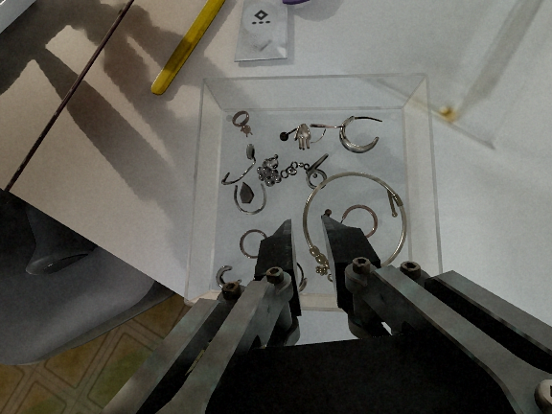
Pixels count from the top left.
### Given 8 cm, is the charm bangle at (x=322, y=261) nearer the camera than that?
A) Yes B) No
B

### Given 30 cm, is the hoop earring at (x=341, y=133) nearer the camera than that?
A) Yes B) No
A

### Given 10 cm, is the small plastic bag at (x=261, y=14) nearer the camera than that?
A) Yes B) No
B

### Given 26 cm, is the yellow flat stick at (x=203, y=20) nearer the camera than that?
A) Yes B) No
A

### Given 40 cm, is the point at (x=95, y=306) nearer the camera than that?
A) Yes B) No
B

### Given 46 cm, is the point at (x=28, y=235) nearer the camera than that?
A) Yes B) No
B

